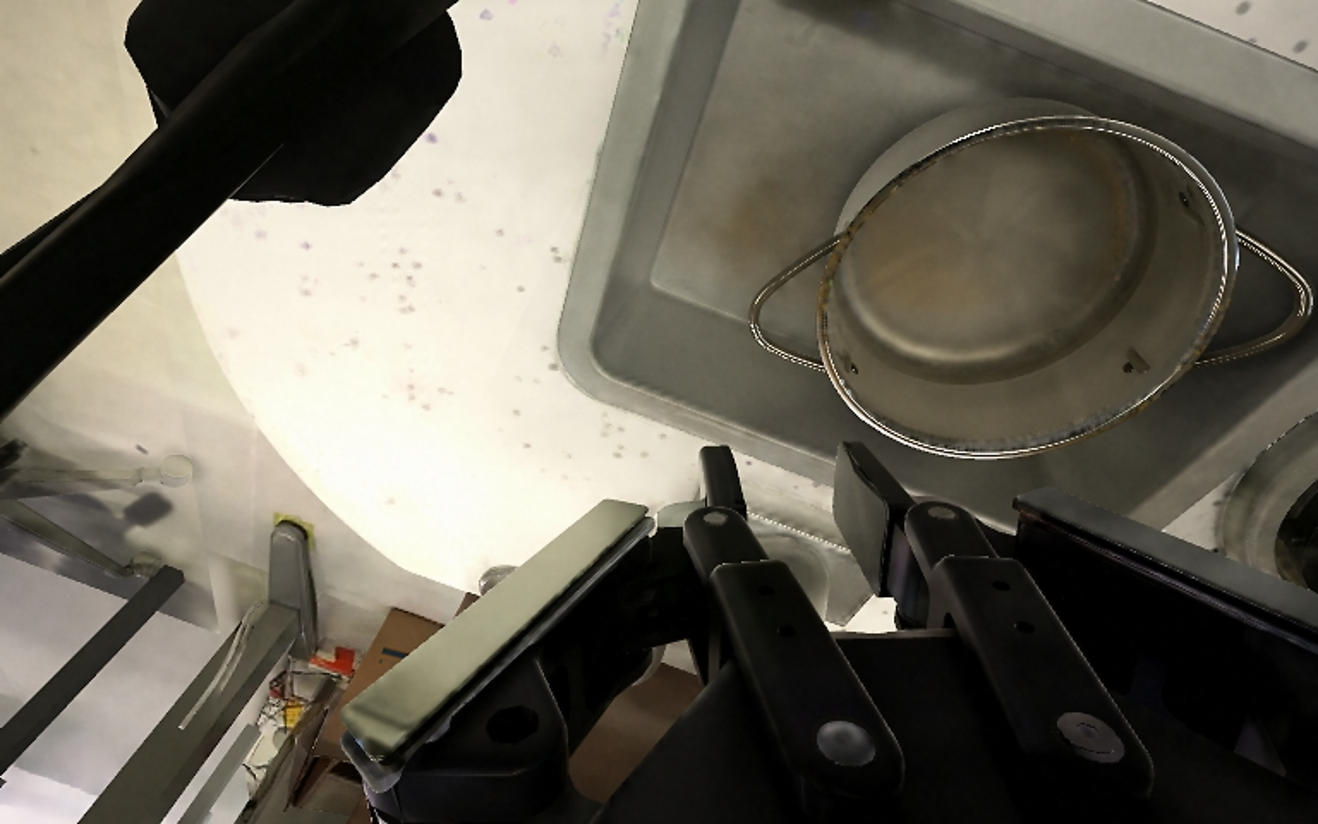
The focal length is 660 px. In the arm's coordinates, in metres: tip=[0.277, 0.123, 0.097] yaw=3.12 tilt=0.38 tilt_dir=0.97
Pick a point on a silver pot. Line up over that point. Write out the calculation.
Silver pot: pixel (1063, 213)
Where the gripper would land: (799, 237)
Offset right in the picture ≈ 0.101 m
Offset up in the picture ≈ 0.018 m
Picture right, in the arm's axes = (cos(yaw), sin(yaw)) = (cos(3.12), sin(3.12)) = (-1.000, 0.022)
Picture up, in the arm's axes = (-sin(yaw), cos(yaw)) = (-0.022, -1.000)
Move = offset right · picture right + offset up · picture up = 0.101 · (-1.000, 0.022) + 0.018 · (-0.022, -1.000) = (-0.101, -0.016) m
New position = tip + move = (0.277, 0.123) + (-0.101, -0.016) = (0.176, 0.107) m
Distance to move = √((-0.101)² + (-0.016)²) = 0.102 m
Lined up before moving (within 0.02 m)? 0.102 ≥ 0.02, so no
